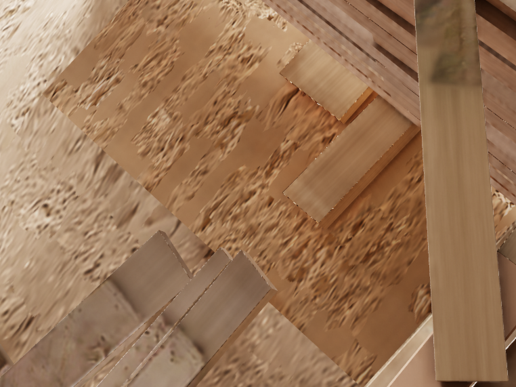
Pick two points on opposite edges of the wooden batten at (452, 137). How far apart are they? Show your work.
Physical size ≈ 4.8 cm
Edge pixels: (421, 140), (486, 135)
Apparent size = √((486 - 421)² + (140 - 135)²) = 65 px
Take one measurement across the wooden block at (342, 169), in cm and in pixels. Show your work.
Physical size ≈ 23.2 cm
Edge pixels: (303, 211), (398, 111)
Apparent size = √((398 - 303)² + (211 - 111)²) = 138 px
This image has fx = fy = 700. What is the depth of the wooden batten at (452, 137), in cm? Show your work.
Distance = focal length × physical size / apparent size = 700 × 4.8 / 65 = 51.7 cm
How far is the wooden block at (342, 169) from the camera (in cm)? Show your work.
Distance = focal length × physical size / apparent size = 700 × 23.2 / 138 = 117.7 cm
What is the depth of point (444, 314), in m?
0.499
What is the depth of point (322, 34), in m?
1.147
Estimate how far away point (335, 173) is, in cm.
118.9
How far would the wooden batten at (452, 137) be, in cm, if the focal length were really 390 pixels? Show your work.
Distance = focal length × physical size / apparent size = 390 × 4.8 / 65 = 28.8 cm
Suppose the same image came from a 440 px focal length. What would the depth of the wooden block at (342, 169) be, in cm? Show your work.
Distance = focal length × physical size / apparent size = 440 × 23.2 / 138 = 74.0 cm
